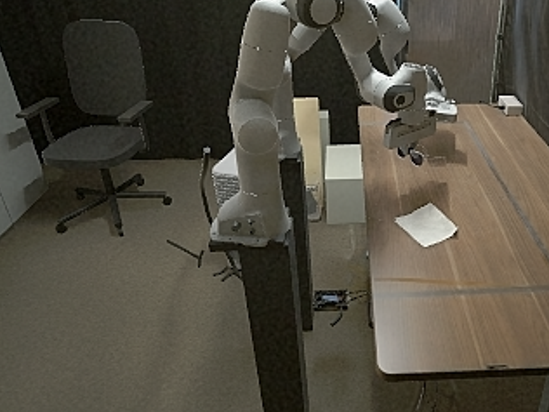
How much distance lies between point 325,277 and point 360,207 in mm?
519

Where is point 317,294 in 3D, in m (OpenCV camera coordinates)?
(0.188, 0.345, 1.982)

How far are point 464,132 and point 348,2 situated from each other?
0.981m

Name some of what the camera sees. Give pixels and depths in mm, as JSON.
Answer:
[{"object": "white paper", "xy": [433, 230], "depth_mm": 1363}]

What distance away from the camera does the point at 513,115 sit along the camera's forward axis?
1.979 meters

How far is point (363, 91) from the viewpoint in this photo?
141.3cm

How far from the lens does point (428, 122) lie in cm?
148.2

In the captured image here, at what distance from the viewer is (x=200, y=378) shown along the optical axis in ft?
7.095

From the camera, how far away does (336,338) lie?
2.222 metres

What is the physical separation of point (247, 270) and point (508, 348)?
73.8 centimetres

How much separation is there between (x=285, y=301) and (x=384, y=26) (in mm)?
957

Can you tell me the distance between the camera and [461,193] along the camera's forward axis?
1.505m

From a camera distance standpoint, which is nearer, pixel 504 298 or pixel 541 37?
pixel 504 298

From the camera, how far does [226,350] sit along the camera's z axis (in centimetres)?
226.2

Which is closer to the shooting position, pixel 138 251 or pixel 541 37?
pixel 541 37

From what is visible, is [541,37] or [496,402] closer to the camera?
[541,37]

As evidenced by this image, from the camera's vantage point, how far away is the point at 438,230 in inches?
53.52

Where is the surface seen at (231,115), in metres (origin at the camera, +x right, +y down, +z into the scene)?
(-0.095, -0.231, 1.244)
